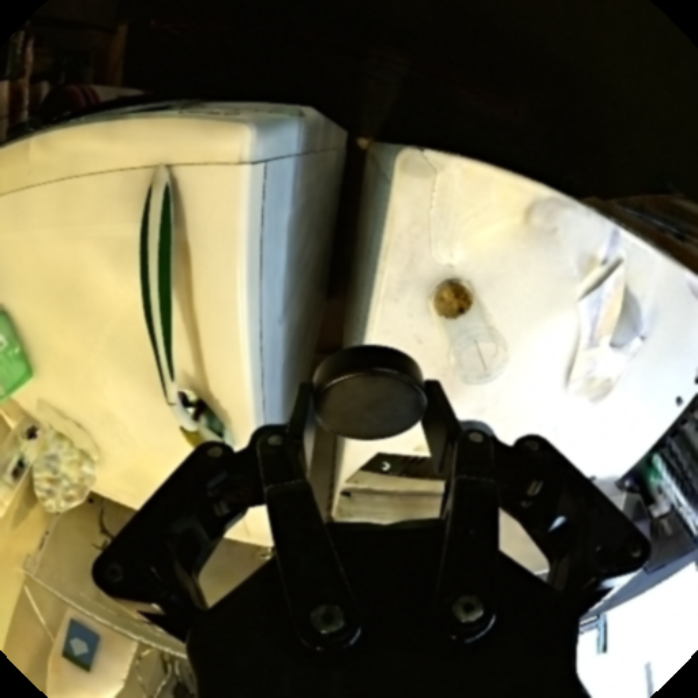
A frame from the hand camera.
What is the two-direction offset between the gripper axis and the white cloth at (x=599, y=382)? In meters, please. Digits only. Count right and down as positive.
0.335, 0.106
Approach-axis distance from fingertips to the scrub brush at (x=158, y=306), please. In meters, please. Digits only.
0.056
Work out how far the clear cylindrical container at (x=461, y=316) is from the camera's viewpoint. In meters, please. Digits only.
0.228
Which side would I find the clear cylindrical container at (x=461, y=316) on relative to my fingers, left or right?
right
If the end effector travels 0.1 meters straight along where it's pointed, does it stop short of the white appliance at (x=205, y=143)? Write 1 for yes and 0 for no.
0
